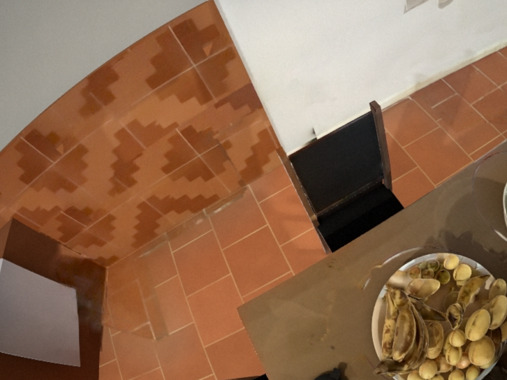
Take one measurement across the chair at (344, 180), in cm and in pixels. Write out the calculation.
Actual size: about 31.8 cm
Opposite edges: (301, 201), (389, 159)
Size in the image = sqrt((389 - 301)^2 + (201 - 159)^2) = 98 px
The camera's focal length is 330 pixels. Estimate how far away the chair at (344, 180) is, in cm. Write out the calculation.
Depth = focal length * actual size / size in the image = 330 * 31.8 / 98 = 107.1 cm
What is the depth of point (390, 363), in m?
0.550
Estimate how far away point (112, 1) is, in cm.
84.4
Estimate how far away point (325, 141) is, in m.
0.899
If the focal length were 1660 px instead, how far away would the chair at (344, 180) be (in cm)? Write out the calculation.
Depth = focal length * actual size / size in the image = 1660 * 31.8 / 98 = 538.7 cm
